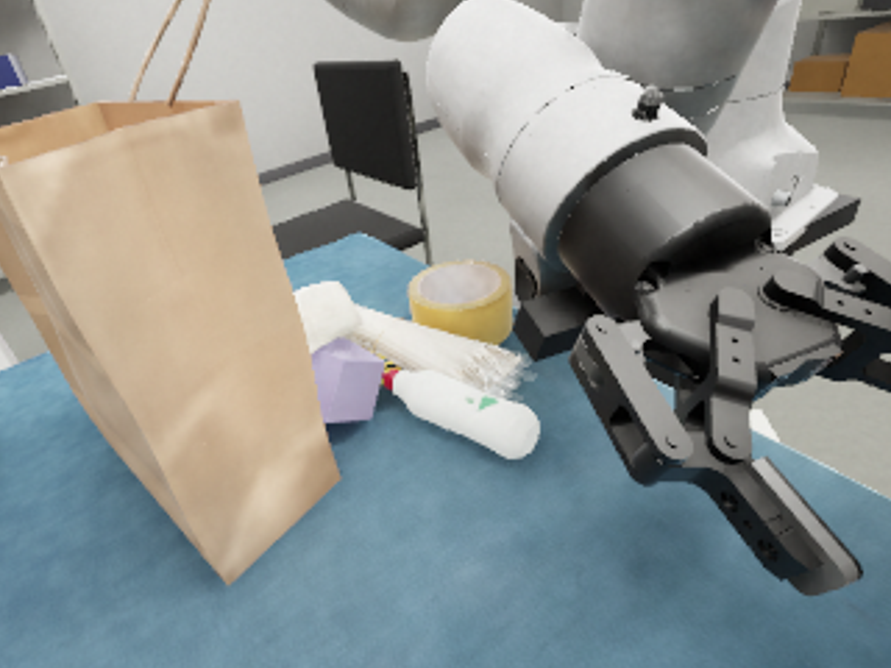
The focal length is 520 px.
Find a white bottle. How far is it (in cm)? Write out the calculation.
Location: (483, 424)
Edge pixels: (395, 375), (537, 441)
Size in the image = √((537 - 395)² + (441 - 375)²) = 157 px
True size ≈ 11.9 cm
Depth = focal length · true size / size in the image = 520 · 11.9 / 157 = 39.4 cm
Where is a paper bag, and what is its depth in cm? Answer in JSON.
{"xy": [118, 285], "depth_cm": 23.2}
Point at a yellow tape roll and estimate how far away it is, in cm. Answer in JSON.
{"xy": [458, 296], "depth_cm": 55.0}
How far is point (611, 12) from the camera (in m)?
0.278
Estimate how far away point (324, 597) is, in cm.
30.8
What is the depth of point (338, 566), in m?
0.324
